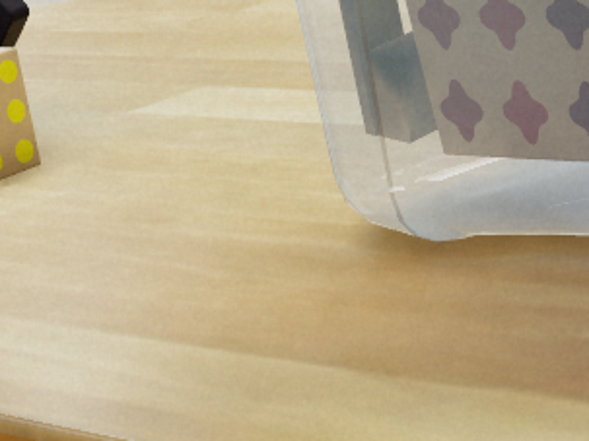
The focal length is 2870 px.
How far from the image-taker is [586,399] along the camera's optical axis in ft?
1.457

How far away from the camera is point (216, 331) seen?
1.710 ft

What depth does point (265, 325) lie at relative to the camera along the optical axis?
51.9cm

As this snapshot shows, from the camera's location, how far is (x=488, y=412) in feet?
1.463

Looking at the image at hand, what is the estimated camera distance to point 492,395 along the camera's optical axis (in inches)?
17.89

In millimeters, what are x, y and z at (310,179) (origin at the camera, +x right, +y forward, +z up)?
(3, 629, 9)

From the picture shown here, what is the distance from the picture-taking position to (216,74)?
2.543 ft

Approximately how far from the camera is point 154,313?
54.1 centimetres

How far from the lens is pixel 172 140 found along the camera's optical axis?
699 millimetres

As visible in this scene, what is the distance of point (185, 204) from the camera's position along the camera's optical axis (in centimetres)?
62.7
